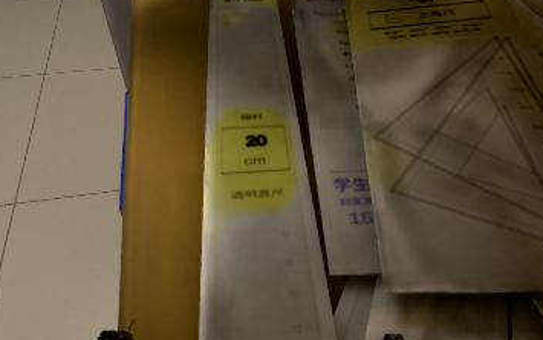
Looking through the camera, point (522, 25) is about 8 in away.
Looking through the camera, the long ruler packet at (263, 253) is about 5 in away.
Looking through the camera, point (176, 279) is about 5 in away.
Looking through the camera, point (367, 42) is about 8 in away.
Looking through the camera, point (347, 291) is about 5 in away.
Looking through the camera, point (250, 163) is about 6 in away.
